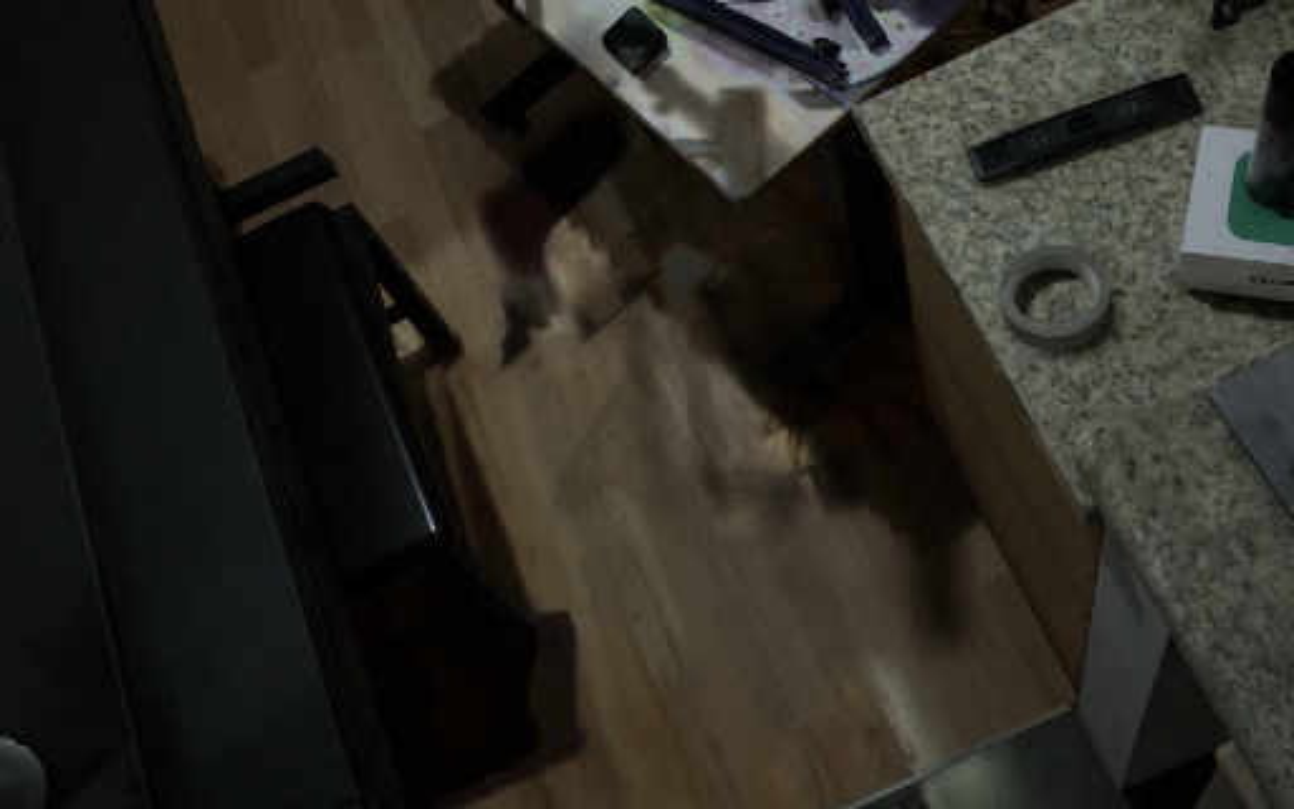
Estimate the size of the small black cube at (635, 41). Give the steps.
Actual span ≈ 6.6 cm
Opposite edges: (616, 22), (654, 60)
Span in pixels = √((654 − 616)² + (60 − 22)²) = 54 px
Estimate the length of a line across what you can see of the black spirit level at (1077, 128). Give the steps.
Actual span ≈ 22.8 cm
Opposite edges: (970, 166), (1193, 88)
Span in pixels = √((1193 − 970)² + (166 − 88)²) = 236 px
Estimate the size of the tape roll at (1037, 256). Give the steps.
Actual span ≈ 9.8 cm
Opposite edges: (1000, 298), (1109, 298)
Span in pixels = 1109 − 1000 = 109 px
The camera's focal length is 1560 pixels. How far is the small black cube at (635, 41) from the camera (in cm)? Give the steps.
Distance = focal length × actual span ÷ span in pixels = 1560 × 6.6 ÷ 54 = 190.7 cm
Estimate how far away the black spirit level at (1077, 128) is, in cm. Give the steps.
Distance = focal length × actual span ÷ span in pixels = 1560 × 22.8 ÷ 236 = 150.7 cm
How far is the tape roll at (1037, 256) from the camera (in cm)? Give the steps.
Distance = focal length × actual span ÷ span in pixels = 1560 × 9.8 ÷ 109 = 140.3 cm
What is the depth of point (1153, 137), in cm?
153.1
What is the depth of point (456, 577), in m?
2.083
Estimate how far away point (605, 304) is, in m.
2.582
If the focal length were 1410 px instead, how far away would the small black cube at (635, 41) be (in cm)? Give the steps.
Distance = focal length × actual span ÷ span in pixels = 1410 × 6.6 ÷ 54 = 172.3 cm
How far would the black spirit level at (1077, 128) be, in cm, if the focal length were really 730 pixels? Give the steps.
Distance = focal length × actual span ÷ span in pixels = 730 × 22.8 ÷ 236 = 70.5 cm
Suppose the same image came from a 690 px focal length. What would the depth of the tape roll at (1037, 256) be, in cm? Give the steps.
Distance = focal length × actual span ÷ span in pixels = 690 × 9.8 ÷ 109 = 62.0 cm
